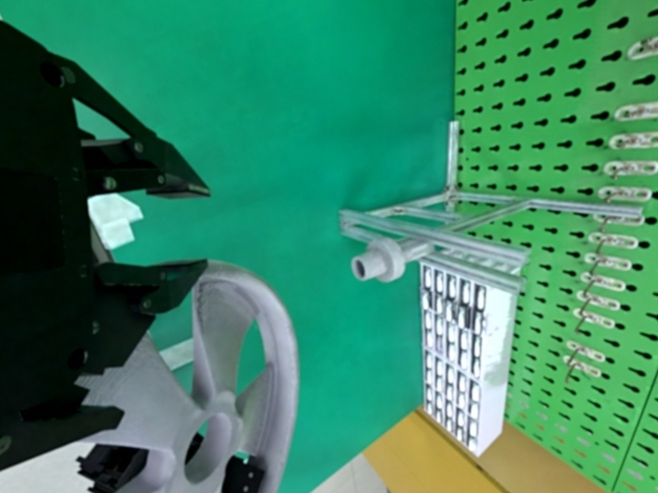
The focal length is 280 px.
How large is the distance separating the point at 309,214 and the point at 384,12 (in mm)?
469

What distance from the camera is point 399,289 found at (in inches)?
33.80

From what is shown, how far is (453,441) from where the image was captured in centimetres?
109.3

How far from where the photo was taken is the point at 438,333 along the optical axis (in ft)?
2.93

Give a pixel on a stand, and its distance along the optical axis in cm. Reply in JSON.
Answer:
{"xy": [394, 255], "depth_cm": 40.7}

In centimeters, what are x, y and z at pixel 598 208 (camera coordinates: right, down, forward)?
(55.5, -7.7, 58.3)

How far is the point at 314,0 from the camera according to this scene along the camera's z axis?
0.53 metres

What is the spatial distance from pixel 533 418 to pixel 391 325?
0.55 m

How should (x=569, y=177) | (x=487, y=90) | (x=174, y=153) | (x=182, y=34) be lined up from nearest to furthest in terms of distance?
(x=174, y=153) → (x=182, y=34) → (x=569, y=177) → (x=487, y=90)

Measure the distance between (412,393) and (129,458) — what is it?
36.34 inches

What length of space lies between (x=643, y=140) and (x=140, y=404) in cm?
83.8

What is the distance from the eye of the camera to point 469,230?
2.878 feet

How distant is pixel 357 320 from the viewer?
31.15 inches

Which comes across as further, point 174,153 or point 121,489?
point 121,489

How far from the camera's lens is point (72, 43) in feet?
1.23

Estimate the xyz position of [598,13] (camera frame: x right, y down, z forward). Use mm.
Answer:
(495, -427, 524)

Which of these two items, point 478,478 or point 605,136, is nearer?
point 605,136

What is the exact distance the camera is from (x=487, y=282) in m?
0.39
